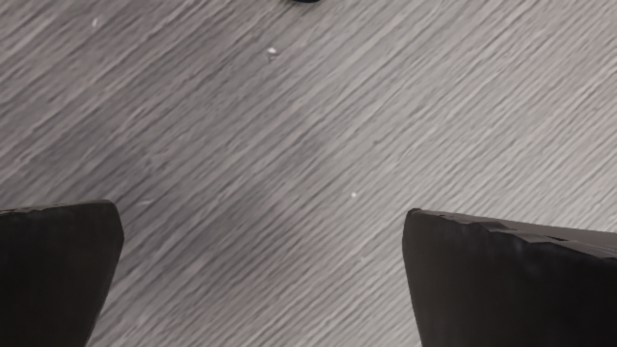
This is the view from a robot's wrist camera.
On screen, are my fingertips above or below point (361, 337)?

above

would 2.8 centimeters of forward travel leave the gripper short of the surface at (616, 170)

yes

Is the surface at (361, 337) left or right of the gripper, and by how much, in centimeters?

right 2.7 centimeters

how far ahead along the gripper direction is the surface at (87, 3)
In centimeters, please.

~7.6 centimeters

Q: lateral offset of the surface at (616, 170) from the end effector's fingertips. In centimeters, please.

right 11.6 centimeters

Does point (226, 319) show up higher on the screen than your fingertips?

no

